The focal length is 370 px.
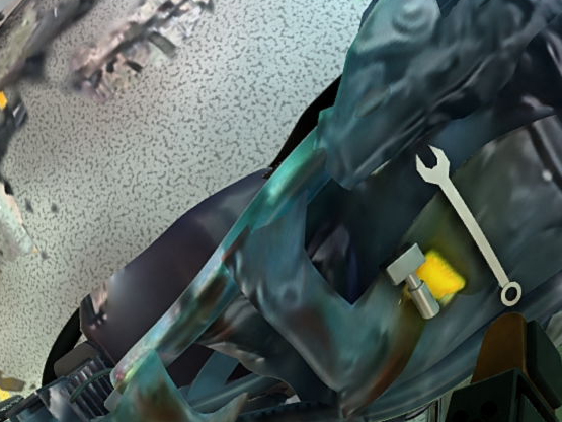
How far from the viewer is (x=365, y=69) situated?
0.636 ft

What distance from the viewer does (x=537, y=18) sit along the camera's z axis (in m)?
0.168

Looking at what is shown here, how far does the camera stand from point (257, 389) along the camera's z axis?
306mm

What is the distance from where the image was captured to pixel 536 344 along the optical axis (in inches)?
3.19

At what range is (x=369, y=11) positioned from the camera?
20.0 centimetres

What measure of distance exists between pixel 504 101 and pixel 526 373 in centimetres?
18.7

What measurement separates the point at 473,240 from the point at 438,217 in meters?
0.026

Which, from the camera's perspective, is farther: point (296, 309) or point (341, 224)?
point (341, 224)

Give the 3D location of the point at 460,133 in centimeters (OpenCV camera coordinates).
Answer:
(11.2, -4.8, 21.2)

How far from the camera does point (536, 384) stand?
7.5 cm

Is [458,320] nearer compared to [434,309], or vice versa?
[434,309]

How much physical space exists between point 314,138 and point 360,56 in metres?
0.054

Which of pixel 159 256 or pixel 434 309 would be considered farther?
pixel 159 256

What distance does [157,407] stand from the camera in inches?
8.29

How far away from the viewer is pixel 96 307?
0.441m

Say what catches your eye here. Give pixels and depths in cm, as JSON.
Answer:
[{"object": "silver flat wrench", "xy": [443, 182], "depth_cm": 19.4}]

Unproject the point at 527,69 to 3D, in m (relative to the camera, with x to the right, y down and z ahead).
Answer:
(0.157, -0.089, 0.190)

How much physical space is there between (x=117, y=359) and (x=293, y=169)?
0.389 m
